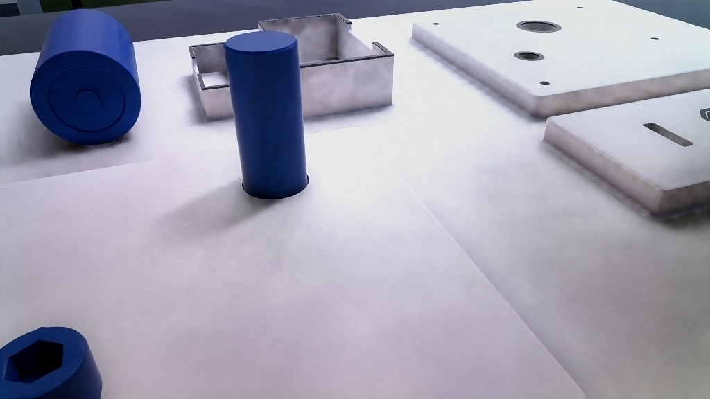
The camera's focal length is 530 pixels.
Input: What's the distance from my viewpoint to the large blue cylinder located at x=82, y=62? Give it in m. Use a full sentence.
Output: By my estimate, the large blue cylinder located at x=82, y=62 is 0.17 m from the camera.
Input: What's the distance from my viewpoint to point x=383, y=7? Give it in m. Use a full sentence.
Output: By my estimate, point x=383, y=7 is 0.37 m from the camera.
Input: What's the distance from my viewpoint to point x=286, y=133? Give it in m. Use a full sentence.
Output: By my estimate, point x=286, y=133 is 0.12 m from the camera.
